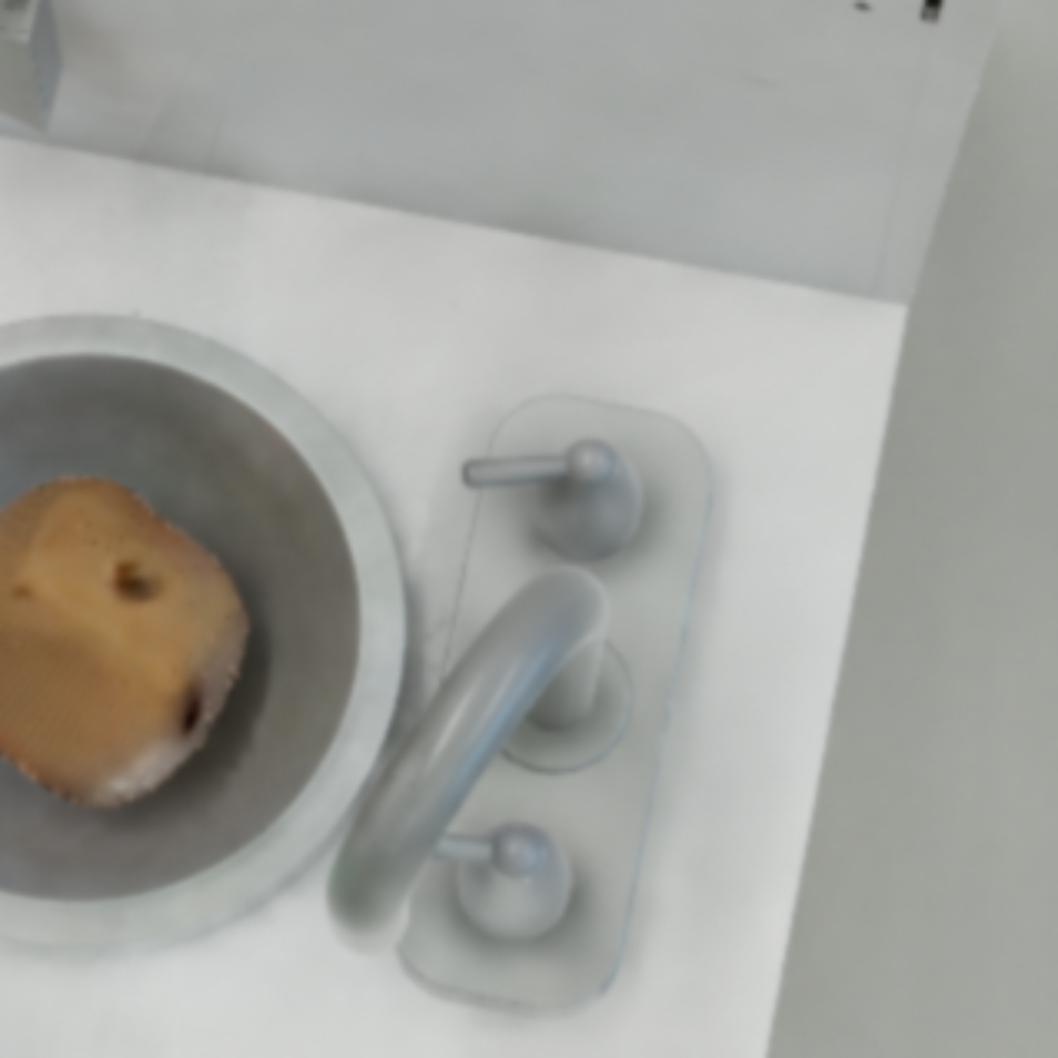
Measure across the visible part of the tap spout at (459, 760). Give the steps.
Physical size ≈ 9.8 cm
Endpoints: (326, 921), (603, 589)
Size in pixels = sqrt((603 - 326)^2 + (921 - 589)^2) = 432 px
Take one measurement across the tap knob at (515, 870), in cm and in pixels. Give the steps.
Physical size ≈ 2.9 cm
Endpoints: (463, 901), (560, 845)
Size in pixels = sqrt((560 - 463)^2 + (901 - 845)^2) = 112 px
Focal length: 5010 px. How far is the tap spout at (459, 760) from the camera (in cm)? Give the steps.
Depth = focal length * physical size / size in pixels = 5010 * 9.8 / 432 = 113.7 cm
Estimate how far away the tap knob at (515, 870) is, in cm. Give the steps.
Depth = focal length * physical size / size in pixels = 5010 * 2.9 / 112 = 129.7 cm
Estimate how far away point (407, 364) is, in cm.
130.2
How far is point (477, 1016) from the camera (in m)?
1.259
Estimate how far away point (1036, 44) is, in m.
1.792
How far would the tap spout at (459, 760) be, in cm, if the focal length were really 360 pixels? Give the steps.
Depth = focal length * physical size / size in pixels = 360 * 9.8 / 432 = 8.2 cm
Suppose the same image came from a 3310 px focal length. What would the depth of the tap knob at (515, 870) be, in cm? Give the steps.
Depth = focal length * physical size / size in pixels = 3310 * 2.9 / 112 = 85.7 cm
